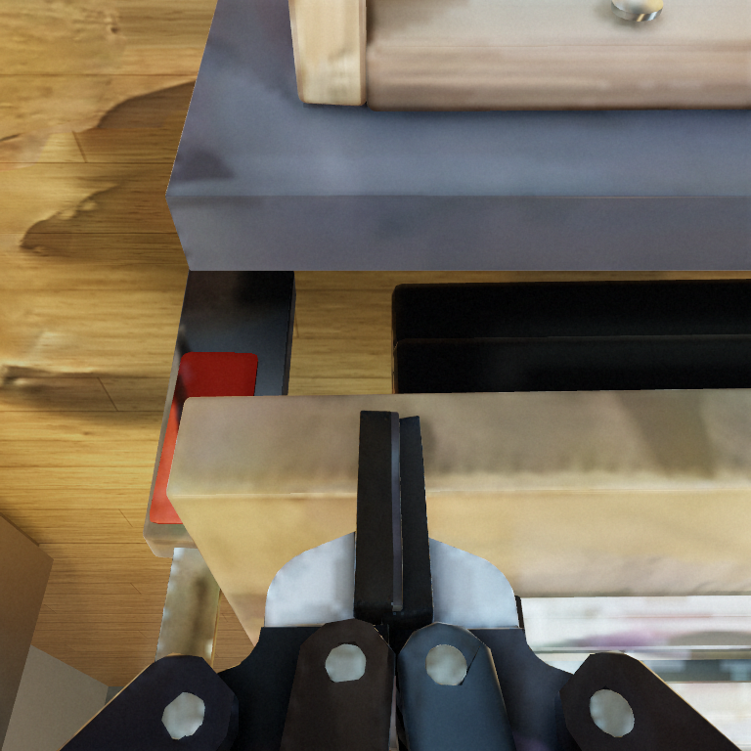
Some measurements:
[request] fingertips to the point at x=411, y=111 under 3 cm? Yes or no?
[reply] no
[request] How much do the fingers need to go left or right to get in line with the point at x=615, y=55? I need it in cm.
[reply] 4.0 right
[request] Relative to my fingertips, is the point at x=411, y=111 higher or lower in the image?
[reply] higher
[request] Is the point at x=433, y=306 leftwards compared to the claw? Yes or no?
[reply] no
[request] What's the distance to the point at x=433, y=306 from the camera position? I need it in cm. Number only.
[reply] 18.7
